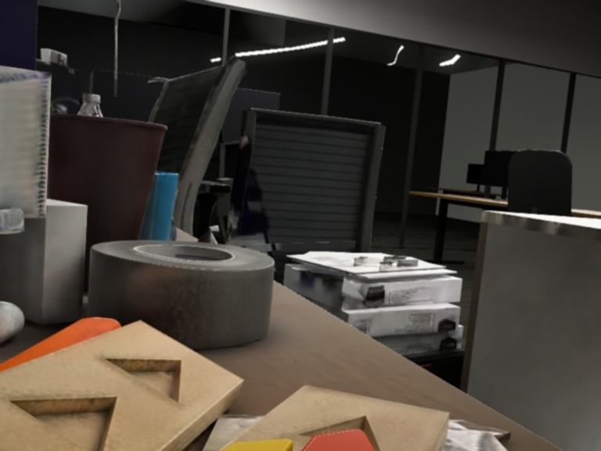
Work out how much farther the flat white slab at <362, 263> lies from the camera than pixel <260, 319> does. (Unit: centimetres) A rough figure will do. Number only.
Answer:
89
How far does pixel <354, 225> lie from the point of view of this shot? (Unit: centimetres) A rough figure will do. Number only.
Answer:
187
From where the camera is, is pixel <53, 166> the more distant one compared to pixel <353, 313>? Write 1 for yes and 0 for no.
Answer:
0
